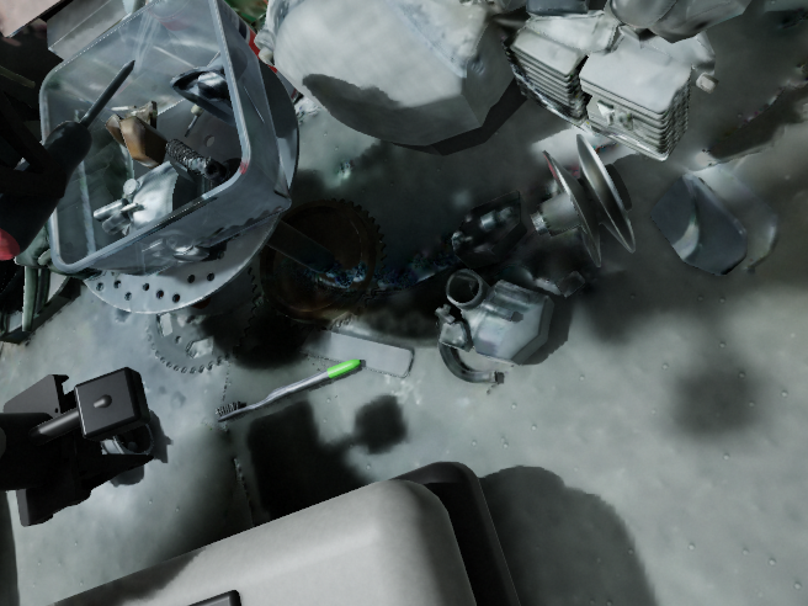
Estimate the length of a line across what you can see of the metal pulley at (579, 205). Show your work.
Physical span ≈ 8.1 cm
Opposite edges: (536, 226), (624, 184)
Span in pixels = √((624 - 536)² + (226 - 184)²) = 98 px
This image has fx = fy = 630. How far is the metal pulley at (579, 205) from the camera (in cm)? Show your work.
Distance from the camera = focal length × physical span / span in pixels = 630 × 8.1 / 98 = 52.1 cm
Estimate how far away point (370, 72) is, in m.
0.54
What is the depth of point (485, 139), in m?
0.67
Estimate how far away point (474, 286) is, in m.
0.60
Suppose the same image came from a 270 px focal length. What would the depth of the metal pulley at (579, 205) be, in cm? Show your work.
Distance from the camera = focal length × physical span / span in pixels = 270 × 8.1 / 98 = 22.3 cm
